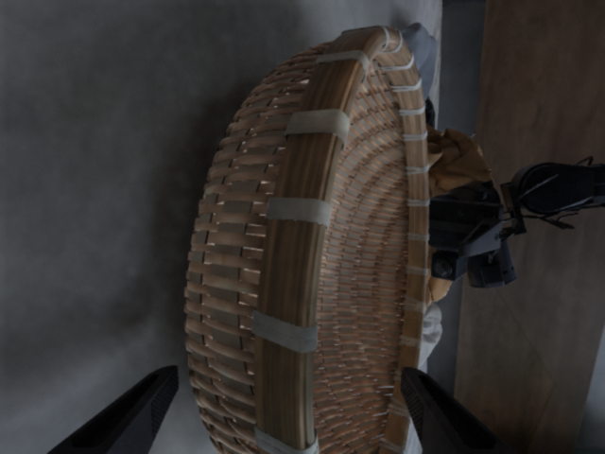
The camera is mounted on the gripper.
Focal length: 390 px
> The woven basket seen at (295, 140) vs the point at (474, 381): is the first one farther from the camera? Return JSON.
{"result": false}
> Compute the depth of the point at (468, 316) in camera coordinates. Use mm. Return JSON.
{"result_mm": 1276}
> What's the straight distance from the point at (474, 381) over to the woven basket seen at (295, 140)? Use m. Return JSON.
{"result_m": 1.479}
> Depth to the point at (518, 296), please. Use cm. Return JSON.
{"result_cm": 120.1}
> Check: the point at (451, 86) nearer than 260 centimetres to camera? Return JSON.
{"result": true}
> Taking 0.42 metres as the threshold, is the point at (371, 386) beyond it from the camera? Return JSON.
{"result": false}
